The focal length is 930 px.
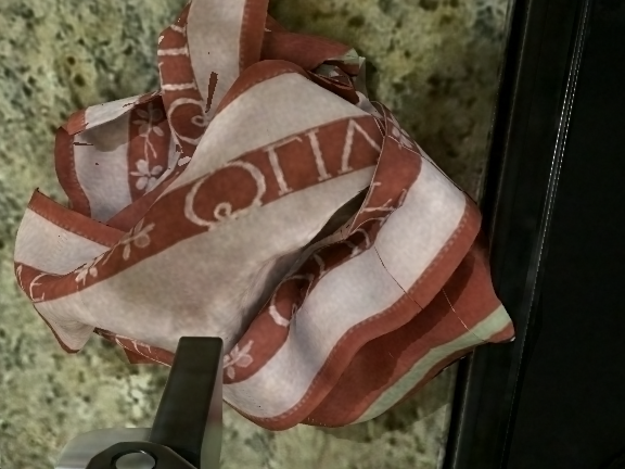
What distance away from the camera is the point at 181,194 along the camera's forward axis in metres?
0.380

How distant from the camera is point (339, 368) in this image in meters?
0.411

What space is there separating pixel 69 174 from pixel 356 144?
164 mm

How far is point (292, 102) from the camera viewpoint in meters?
0.386

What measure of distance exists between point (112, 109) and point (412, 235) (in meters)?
0.162

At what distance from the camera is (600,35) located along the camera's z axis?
36.9cm

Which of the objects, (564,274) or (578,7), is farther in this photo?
(564,274)

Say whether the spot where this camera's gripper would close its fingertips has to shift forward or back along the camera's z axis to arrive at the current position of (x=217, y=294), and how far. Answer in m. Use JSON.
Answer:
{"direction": "forward", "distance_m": 0.220}

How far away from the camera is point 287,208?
0.382 meters

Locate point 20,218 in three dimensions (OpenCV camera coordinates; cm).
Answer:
(-16.4, -0.9, 51.9)

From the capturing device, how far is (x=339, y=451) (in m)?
0.539

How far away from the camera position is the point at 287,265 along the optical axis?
0.436m

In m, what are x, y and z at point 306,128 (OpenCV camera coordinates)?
(-0.002, -0.043, 0.384)

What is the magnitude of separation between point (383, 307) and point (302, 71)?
0.108 m

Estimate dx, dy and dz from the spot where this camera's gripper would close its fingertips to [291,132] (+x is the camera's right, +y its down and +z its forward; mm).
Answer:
(-36, -65, 214)

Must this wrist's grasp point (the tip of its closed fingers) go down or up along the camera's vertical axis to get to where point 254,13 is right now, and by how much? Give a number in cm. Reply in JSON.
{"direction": "up", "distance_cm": 12.1}

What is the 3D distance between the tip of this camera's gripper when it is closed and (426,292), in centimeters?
22.6

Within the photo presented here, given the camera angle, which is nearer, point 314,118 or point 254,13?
point 314,118

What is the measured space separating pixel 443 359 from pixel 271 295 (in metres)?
0.088

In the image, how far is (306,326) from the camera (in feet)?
1.389

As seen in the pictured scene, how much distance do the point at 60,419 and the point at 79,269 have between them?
0.197m

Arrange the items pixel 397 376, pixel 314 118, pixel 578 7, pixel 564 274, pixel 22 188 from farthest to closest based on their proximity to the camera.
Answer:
pixel 22 188, pixel 397 376, pixel 564 274, pixel 314 118, pixel 578 7

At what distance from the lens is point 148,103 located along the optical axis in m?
0.468

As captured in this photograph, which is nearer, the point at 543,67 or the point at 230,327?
the point at 543,67

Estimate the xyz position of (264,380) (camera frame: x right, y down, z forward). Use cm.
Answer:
(-2.1, 6.5, 41.4)

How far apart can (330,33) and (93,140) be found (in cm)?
13.3

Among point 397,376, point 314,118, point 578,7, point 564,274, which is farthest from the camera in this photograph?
point 397,376
